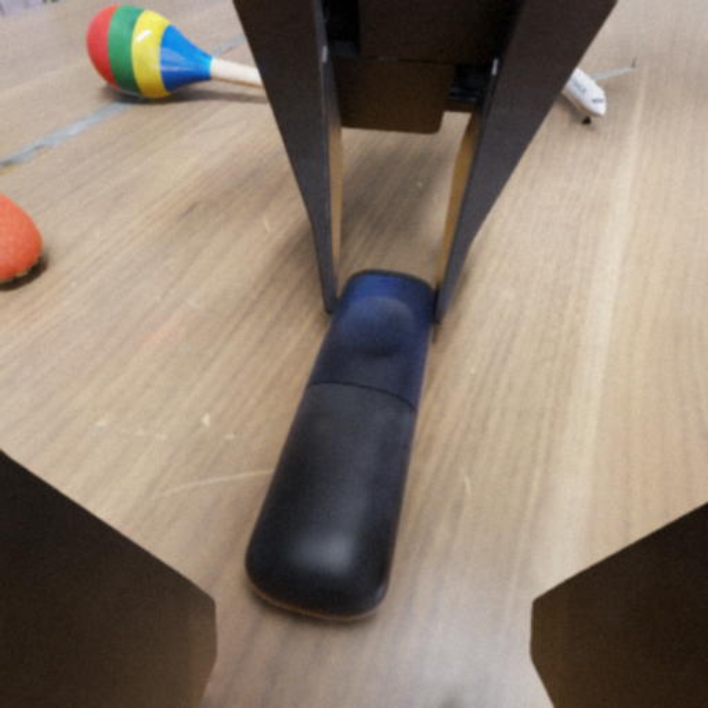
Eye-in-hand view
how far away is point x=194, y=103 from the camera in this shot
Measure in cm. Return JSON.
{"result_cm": 38.3}
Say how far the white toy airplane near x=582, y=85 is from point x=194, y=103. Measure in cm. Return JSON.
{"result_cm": 28.3}
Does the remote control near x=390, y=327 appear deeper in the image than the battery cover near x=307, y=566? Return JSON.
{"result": true}
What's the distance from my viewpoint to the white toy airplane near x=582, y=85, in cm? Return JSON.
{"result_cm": 35.5}
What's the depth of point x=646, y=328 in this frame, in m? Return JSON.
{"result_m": 0.220}
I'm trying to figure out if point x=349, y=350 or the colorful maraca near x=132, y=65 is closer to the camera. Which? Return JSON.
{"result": "point x=349, y=350"}
